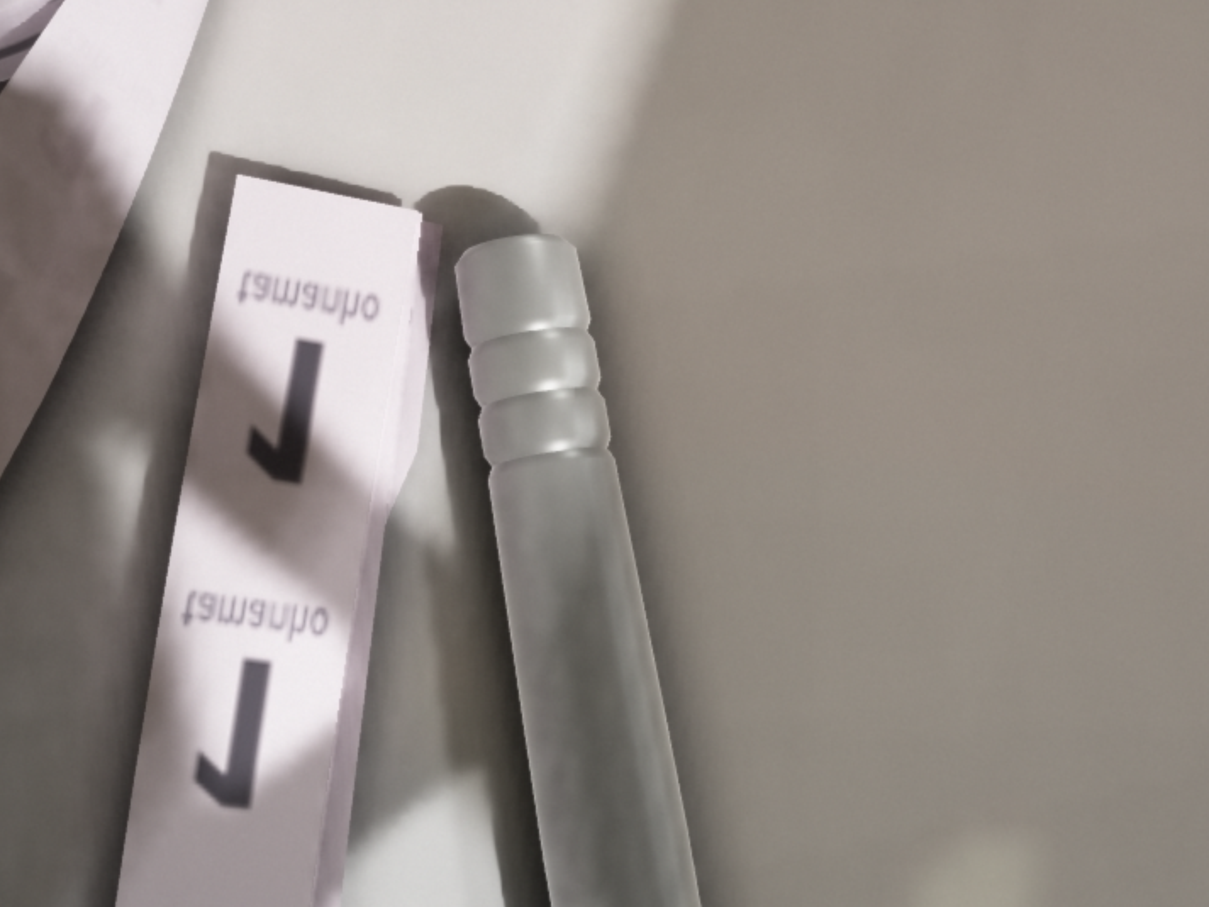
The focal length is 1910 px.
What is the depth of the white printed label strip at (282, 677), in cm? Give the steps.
Actual size ≈ 1.7 cm
Opposite edges: (154, 659), (364, 690)
Size in the image = sqrt((364 - 154)^2 + (690 - 659)^2) = 212 px
Depth = focal length * actual size / size in the image = 1910 * 1.7 / 212 = 15.3 cm
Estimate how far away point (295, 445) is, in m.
0.16
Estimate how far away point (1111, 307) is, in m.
0.17
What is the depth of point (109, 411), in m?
0.16
